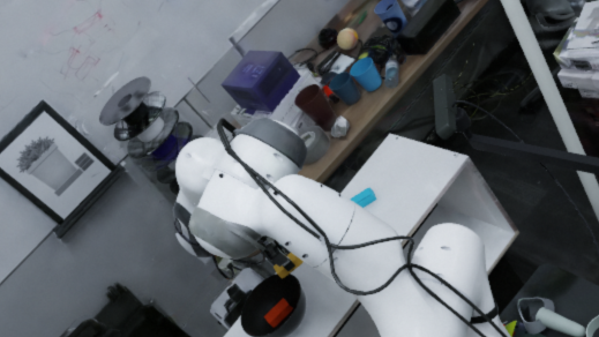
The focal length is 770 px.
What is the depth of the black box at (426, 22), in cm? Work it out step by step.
True size ≈ 10.5 cm
Edges: (416, 14), (442, 36)
Size in pixels = √((442 - 416)² + (36 - 14)²) = 34 px
Distance from the camera = focal length × true size / size in pixels = 770 × 10.5 / 34 = 237.8 cm
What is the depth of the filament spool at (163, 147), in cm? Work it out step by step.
True size ≈ 20.1 cm
Edges: (141, 163), (191, 129)
Size in pixels = √((191 - 141)² + (163 - 129)²) = 60 px
Distance from the camera = focal length × true size / size in pixels = 770 × 20.1 / 60 = 258.0 cm
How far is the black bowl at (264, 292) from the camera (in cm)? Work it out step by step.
True size ≈ 17.1 cm
Edges: (249, 335), (300, 283)
Size in pixels = √((300 - 249)² + (335 - 283)²) = 73 px
Distance from the camera = focal length × true size / size in pixels = 770 × 17.1 / 73 = 180.4 cm
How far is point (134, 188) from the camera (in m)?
2.648
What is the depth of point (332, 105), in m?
2.439
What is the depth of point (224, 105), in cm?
272.5
